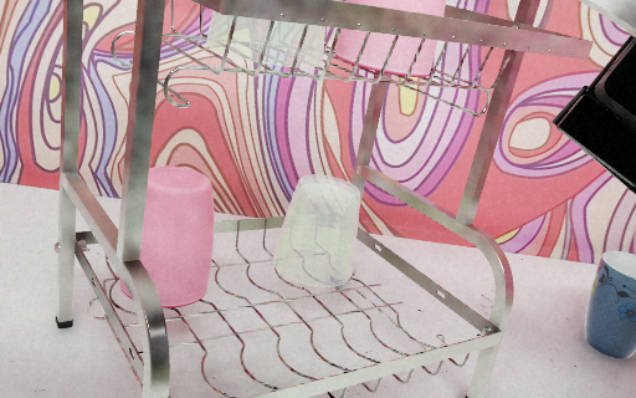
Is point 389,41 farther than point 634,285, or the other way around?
point 634,285

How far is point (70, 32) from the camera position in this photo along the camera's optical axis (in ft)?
1.525

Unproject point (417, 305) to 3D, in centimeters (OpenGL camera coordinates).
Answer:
(11.6, -12.3, -72.8)

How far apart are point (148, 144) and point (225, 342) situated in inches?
11.00

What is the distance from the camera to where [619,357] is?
69.9 centimetres

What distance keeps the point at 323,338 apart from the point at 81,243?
24.8cm

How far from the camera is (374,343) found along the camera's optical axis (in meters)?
0.634

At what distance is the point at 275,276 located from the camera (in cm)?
72.6

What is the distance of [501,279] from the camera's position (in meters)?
0.531

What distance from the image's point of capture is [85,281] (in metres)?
0.638

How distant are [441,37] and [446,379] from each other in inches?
14.15

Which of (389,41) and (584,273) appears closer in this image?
(389,41)

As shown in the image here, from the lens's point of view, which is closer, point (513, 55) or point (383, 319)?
point (513, 55)

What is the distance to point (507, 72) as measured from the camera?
51.6 cm

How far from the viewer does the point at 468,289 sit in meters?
0.794

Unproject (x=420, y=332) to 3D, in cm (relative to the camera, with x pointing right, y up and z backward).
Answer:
(11.0, -14.3, -67.2)

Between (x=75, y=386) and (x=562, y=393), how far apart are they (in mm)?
451
